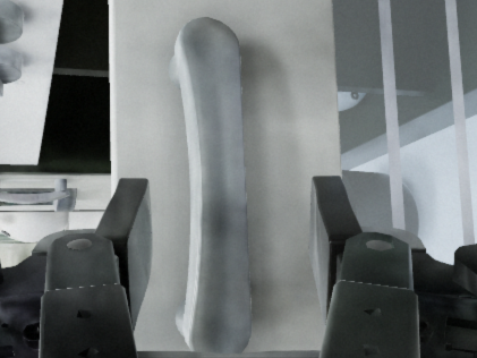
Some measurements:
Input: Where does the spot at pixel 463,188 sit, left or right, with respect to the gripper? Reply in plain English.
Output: The spot at pixel 463,188? right.
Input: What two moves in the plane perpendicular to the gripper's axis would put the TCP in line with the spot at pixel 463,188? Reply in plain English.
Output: Move 9.1cm right and 2.5cm down.
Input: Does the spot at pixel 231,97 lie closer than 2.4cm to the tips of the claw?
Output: no
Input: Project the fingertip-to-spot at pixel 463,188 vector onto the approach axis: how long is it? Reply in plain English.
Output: The spot at pixel 463,188: 8.4cm.
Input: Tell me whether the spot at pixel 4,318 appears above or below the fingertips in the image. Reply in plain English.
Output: The spot at pixel 4,318 appears below the fingertips in the image.
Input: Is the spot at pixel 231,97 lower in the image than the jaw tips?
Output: No.
